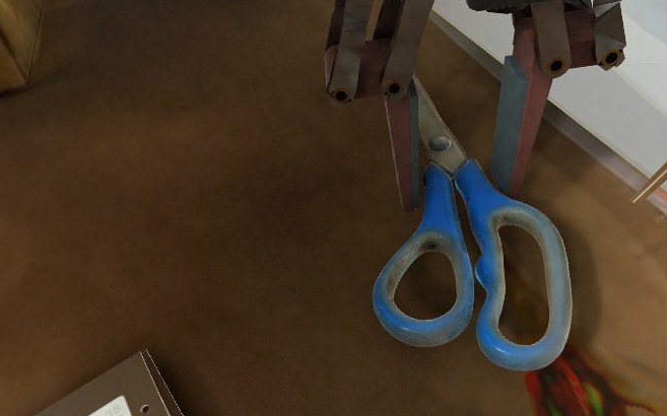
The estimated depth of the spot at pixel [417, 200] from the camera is 215 mm.
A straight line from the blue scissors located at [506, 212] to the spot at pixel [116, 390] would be 171 mm long.
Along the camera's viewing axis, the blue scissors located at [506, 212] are 200 mm out.
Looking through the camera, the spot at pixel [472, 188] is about 210 mm away.
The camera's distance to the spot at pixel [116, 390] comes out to 189 mm.
